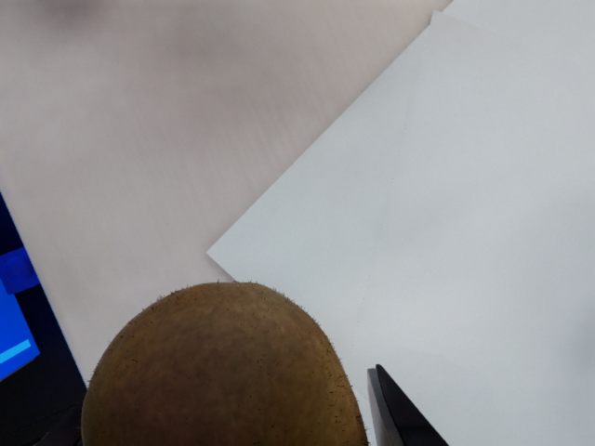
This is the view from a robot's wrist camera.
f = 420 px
### Distance from the spot at pixel (234, 27) to the spot at pixel (176, 220), in mm?
81 mm

### Find the depth of the spot at pixel (241, 163). (Unit: mm)
170 mm

### Give me the range from the camera to the spot at pixel (570, 409). (Unit: mm)
190 mm

### What distance separates the spot at pixel (517, 383) from the camera, in mm?
186 mm

### What distance separates the spot at pixel (176, 220) from the camera, in mm?
165 mm

